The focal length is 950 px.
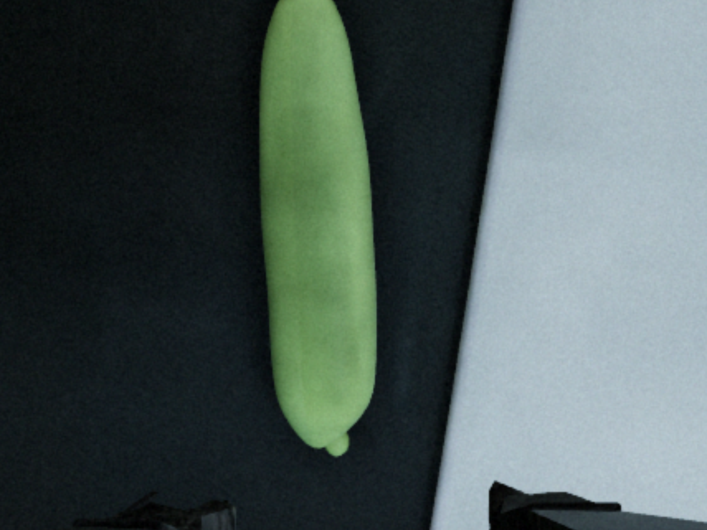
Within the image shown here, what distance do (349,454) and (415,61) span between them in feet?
0.288

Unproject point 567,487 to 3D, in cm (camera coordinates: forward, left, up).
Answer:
(20.4, -4.6, -4.8)

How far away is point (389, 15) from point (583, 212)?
0.057 m

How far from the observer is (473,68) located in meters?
0.194

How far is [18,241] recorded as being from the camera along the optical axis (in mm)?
211

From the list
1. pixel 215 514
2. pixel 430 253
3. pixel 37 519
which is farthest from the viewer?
pixel 37 519

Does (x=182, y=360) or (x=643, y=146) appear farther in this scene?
(x=182, y=360)

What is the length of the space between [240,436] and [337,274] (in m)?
0.052

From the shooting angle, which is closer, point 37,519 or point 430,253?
point 430,253

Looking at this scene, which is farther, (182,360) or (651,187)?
(182,360)

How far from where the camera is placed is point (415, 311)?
206 mm

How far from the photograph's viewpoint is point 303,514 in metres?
0.218

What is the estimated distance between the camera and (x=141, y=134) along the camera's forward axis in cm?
20.4

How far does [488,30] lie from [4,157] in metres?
0.106

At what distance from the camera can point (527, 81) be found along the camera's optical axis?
18.8 centimetres

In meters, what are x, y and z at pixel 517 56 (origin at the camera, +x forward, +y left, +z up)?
(0.187, -0.033, 0.042)

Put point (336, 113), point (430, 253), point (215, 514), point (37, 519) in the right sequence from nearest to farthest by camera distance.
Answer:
point (215, 514), point (336, 113), point (430, 253), point (37, 519)

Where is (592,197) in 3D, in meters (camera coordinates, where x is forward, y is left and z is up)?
(0.191, -0.049, 0.014)

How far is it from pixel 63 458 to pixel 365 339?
0.080 metres

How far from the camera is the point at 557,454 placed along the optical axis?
0.203 m

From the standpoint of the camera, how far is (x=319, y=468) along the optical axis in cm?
21.5

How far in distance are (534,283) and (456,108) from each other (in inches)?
1.58

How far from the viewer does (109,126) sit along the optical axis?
0.204 metres
